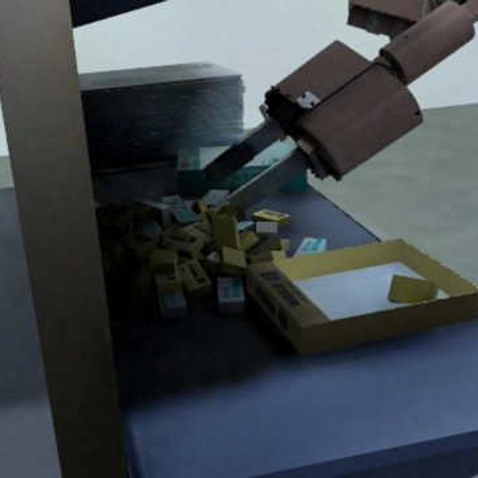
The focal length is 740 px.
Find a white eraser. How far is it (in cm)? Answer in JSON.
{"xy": [186, 215], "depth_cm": 75.5}
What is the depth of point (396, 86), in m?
0.689
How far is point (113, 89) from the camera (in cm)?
103.2
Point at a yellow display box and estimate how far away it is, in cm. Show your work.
Pixel: (325, 307)
Edges: (265, 311), (462, 277)
Size in pixels = √((462 − 265)² + (311 − 277)²) = 200 px
Physical size ≈ 16.5 cm
Distance from the camera = focal length × physical size / size in pixels = 740 × 16.5 / 200 = 61.0 cm
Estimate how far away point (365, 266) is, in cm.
68.9
